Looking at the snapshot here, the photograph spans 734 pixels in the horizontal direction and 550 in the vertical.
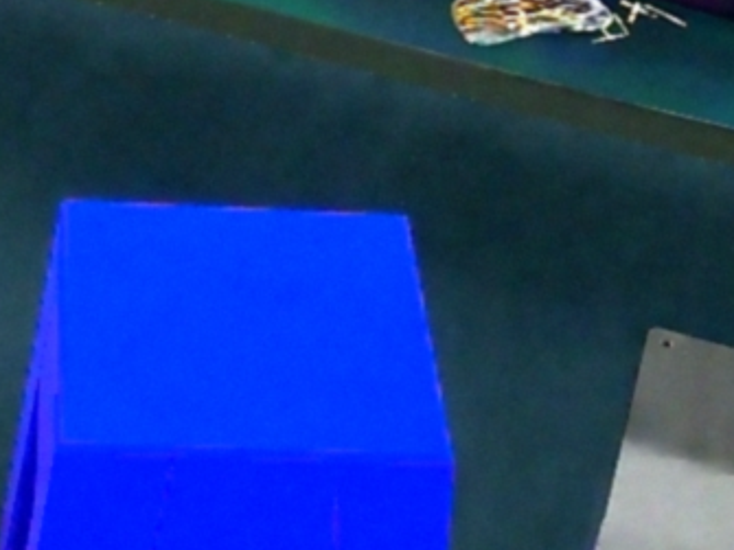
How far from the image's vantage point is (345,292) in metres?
1.462

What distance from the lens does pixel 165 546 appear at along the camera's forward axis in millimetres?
1355

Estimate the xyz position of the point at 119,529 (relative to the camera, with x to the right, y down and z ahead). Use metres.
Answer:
(-0.176, 0.181, 1.340)

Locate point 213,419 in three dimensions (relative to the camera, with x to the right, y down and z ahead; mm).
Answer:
(-108, 102, 1333)

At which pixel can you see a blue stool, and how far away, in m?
(281, 426), 1.338 m

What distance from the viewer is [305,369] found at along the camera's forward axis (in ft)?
4.553

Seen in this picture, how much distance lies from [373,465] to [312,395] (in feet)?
0.238

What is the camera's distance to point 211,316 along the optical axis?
1.418 metres

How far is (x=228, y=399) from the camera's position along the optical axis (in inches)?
53.19

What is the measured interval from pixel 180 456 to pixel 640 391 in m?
0.628

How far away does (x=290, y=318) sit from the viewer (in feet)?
4.687

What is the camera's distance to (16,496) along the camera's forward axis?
5.380 feet

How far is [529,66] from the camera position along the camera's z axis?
1.612 metres
